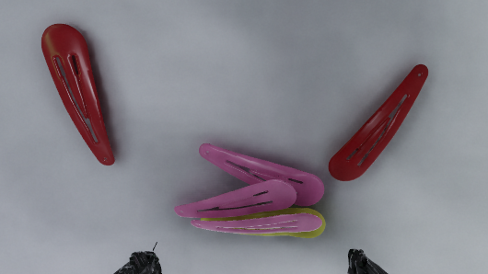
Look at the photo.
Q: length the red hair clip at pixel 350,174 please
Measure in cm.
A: Approximately 4.2 centimeters.
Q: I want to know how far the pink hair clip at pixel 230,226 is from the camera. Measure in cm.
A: Approximately 10.7 centimeters.
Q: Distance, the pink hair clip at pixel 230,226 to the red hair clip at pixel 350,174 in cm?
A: Approximately 4.4 centimeters.
